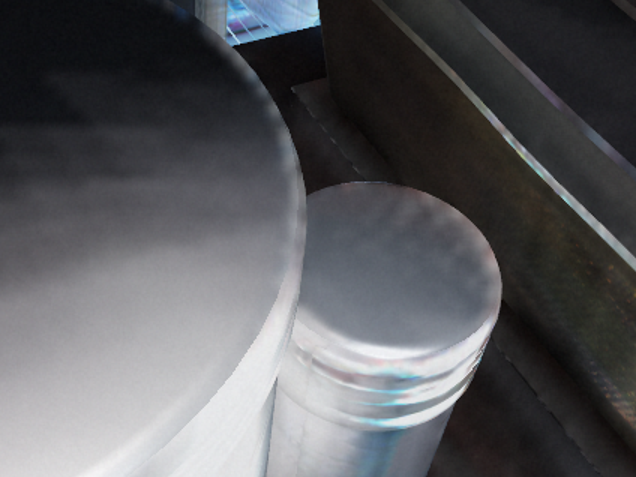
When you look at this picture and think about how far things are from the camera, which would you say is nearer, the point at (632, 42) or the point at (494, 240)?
point at (632, 42)
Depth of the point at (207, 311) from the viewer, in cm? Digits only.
10.5
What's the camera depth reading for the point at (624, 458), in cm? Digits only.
27.5
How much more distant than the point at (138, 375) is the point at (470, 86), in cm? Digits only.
12.1
